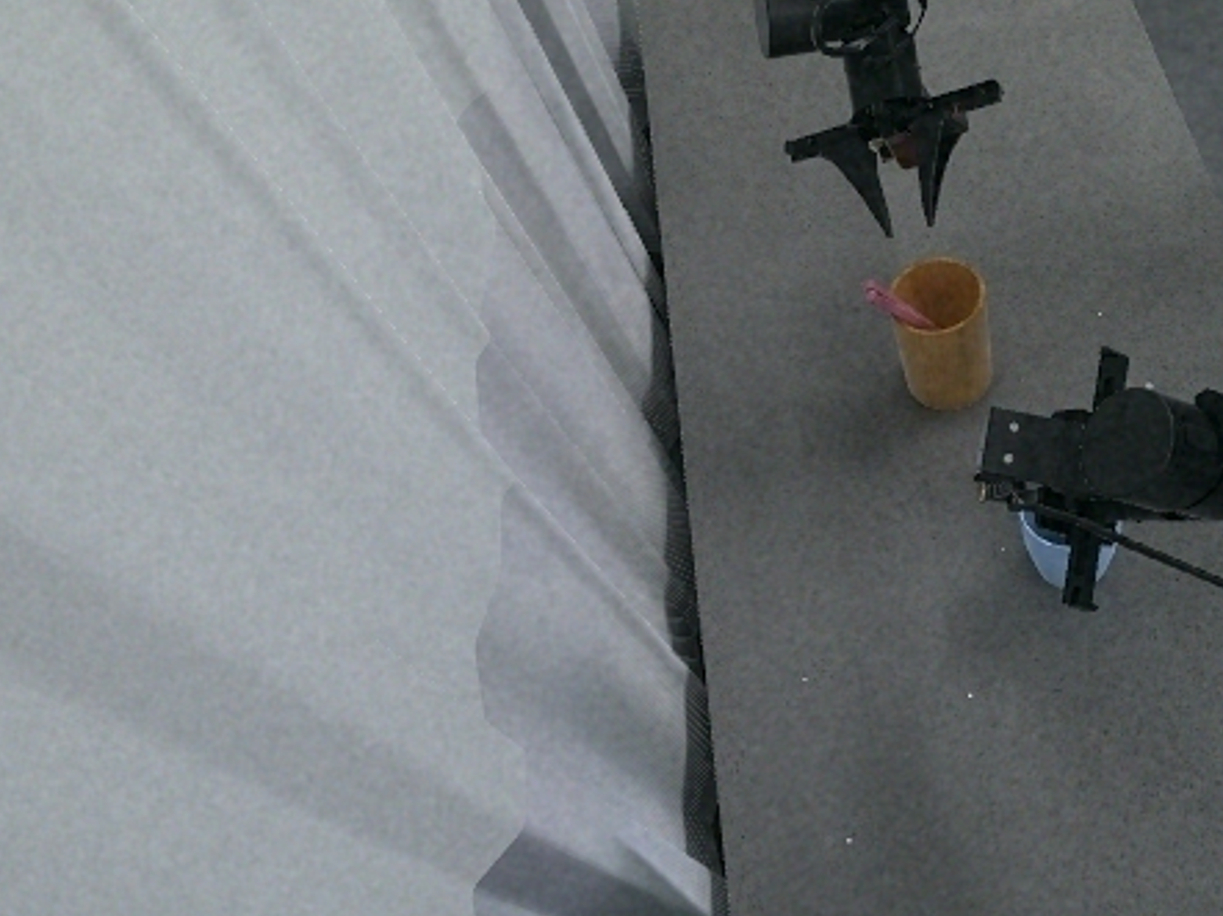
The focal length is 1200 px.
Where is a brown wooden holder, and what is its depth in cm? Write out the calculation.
Position in the image: (942, 380)
Endpoints: (934, 257), (948, 409)
Size in pixels = √((948 − 934)² + (409 − 257)²) = 153 px
Physical size ≈ 14.4 cm
Distance = focal length × physical size / size in pixels = 1200 × 14.4 / 153 = 112.9 cm
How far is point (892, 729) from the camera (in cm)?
99.7
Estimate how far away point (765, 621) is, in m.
1.078
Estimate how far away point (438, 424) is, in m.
0.690
